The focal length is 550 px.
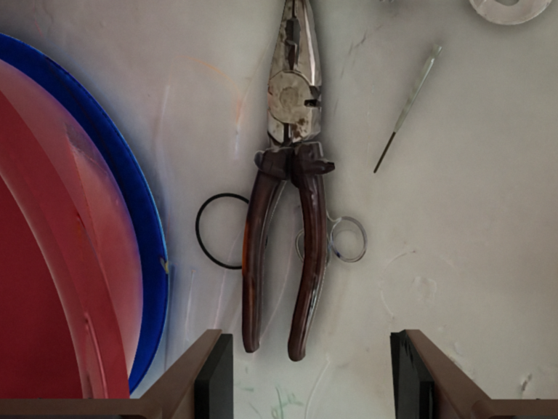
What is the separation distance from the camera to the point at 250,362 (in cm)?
34.8

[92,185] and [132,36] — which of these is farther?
[132,36]

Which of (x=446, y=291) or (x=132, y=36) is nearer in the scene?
(x=446, y=291)

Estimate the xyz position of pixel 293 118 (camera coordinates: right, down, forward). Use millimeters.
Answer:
(7, -46, 281)

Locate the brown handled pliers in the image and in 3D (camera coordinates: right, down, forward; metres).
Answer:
(287, 89), at (0.004, -0.061, 0.279)

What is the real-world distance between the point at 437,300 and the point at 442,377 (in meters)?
0.19

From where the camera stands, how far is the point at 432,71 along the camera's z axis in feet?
0.87

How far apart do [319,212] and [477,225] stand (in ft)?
0.27

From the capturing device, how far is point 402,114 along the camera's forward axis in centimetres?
27.3

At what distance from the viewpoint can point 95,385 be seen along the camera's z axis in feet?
0.71

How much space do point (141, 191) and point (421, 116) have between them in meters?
0.17

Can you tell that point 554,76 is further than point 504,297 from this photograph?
No

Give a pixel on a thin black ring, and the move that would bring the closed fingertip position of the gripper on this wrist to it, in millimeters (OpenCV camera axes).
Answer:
(224, 194), offset (-40, -54, 175)

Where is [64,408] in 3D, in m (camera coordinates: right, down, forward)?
(-0.032, 0.030, 0.085)

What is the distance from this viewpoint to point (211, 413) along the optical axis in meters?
0.12

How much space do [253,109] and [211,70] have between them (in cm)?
3.2

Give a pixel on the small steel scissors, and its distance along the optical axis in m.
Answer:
(330, 223), 0.301 m

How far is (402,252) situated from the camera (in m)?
0.29

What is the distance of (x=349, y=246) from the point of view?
0.30 metres

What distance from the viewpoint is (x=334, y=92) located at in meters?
0.29
